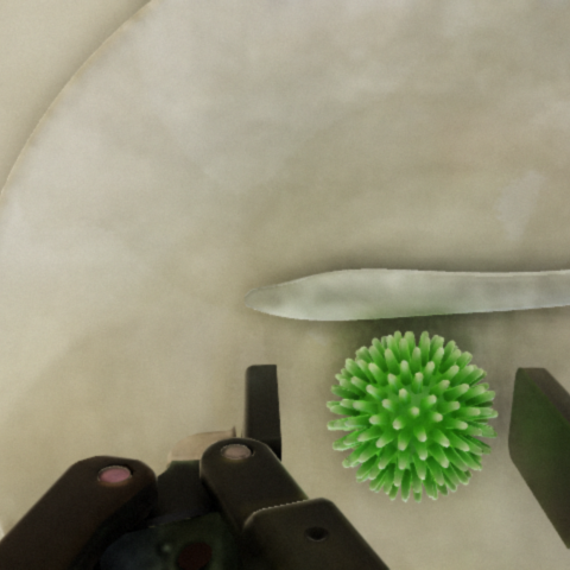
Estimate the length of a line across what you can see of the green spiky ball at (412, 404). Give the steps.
Actual size ≈ 3.5 cm
Edges: (412, 332), (412, 488)
Size in the image = 488 - 332 = 156 px
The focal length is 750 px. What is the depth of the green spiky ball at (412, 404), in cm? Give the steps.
Distance from the camera = focal length × actual size / size in the image = 750 × 3.5 / 156 = 16.8 cm
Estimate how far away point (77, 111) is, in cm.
14.8
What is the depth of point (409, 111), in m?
0.164
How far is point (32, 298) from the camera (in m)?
0.166
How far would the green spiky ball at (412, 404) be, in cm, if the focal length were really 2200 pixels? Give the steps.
Distance from the camera = focal length × actual size / size in the image = 2200 × 3.5 / 156 = 49.4 cm
